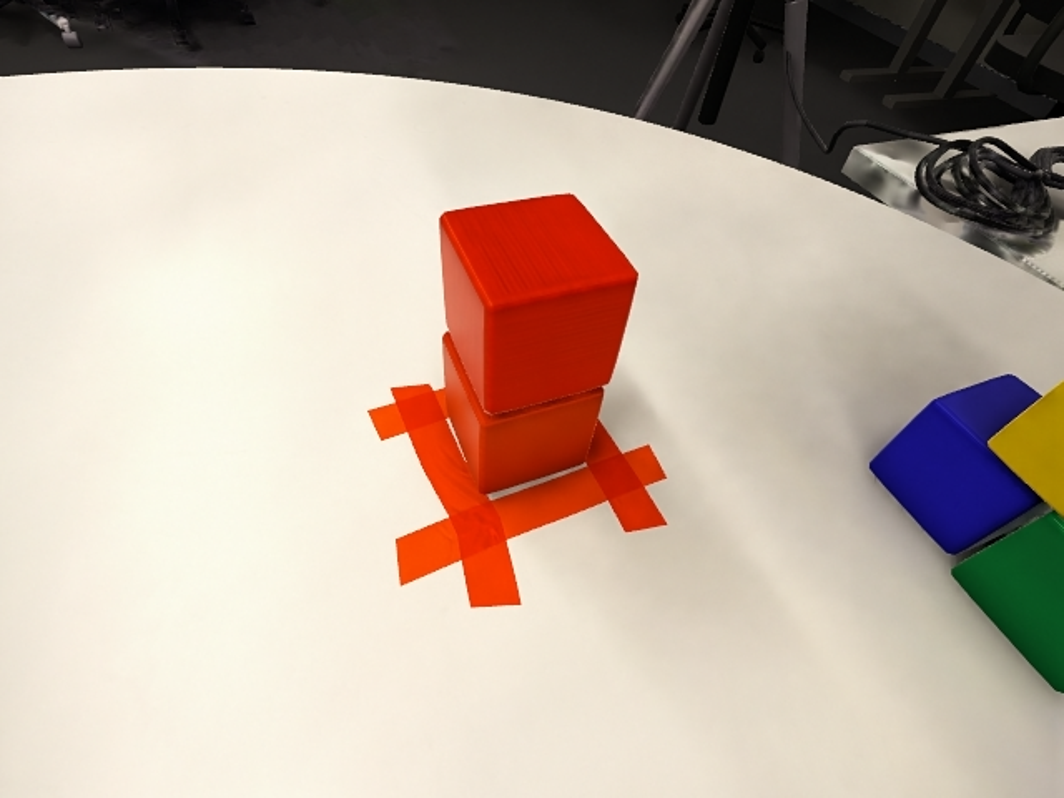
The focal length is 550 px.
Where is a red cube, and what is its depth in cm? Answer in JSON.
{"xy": [562, 311], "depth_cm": 16.1}
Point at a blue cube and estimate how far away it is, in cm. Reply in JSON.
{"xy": [923, 464], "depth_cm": 22.3}
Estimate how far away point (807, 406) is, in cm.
27.2
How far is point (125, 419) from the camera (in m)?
0.23
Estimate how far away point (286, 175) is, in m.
0.37
